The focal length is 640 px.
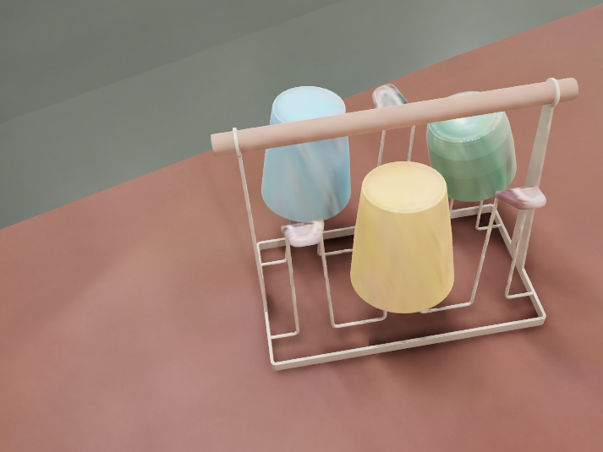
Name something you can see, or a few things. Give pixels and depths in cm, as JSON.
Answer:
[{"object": "yellow cup", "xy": [394, 209], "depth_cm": 39.5}, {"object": "cup rack", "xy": [291, 133], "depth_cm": 39.9}]

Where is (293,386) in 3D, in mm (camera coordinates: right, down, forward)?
(-6, 125, 497)

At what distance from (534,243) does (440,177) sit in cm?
19.8

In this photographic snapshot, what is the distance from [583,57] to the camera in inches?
28.85

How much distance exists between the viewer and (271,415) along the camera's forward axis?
0.483 m

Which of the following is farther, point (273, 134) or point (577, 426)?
point (577, 426)

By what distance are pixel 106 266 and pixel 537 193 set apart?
0.384 meters

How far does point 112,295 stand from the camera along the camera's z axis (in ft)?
1.866

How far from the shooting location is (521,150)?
643 millimetres

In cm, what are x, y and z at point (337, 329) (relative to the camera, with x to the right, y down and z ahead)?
(3.0, 8.6, 52.7)

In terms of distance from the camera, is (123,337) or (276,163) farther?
(123,337)

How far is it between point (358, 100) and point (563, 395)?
38.5cm

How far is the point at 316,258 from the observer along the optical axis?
1.892ft

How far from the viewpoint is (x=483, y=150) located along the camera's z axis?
478 mm

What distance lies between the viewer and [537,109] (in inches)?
26.84

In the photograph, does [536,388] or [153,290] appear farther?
[153,290]

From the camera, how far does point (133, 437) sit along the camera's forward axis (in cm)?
48.2

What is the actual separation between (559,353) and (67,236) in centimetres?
45.4
